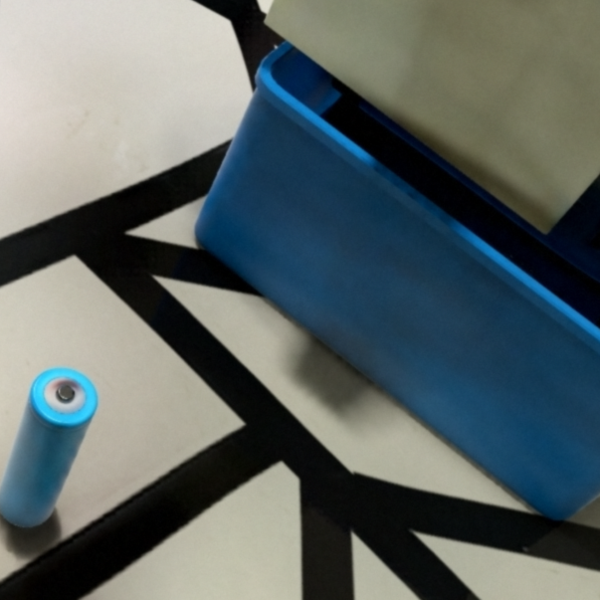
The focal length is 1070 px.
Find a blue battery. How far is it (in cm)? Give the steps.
Location: (72, 396)
Opposite edges: (15, 437), (75, 457)
Size in the image = √((75 - 15)² + (457 - 437)²) = 63 px
Actual size ≈ 1.8 cm
Depth = focal length · actual size / size in the image = 1070 · 1.8 / 63 = 30.6 cm
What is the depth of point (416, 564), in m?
0.374
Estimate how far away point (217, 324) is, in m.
0.403
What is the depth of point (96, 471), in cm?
35.5
